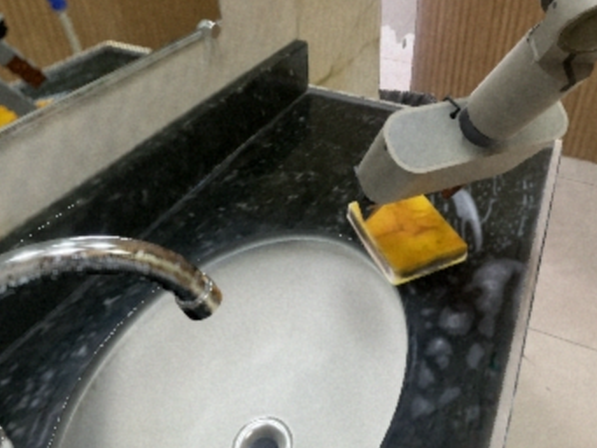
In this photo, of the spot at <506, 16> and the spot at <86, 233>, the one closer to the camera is the spot at <86, 233>.
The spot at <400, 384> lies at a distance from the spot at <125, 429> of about 10 inches.
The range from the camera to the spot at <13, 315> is 19 inches.
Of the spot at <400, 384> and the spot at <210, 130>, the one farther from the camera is the spot at <210, 130>.
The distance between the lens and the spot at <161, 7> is 20 inches.
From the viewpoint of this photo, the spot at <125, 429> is 21 inches away.
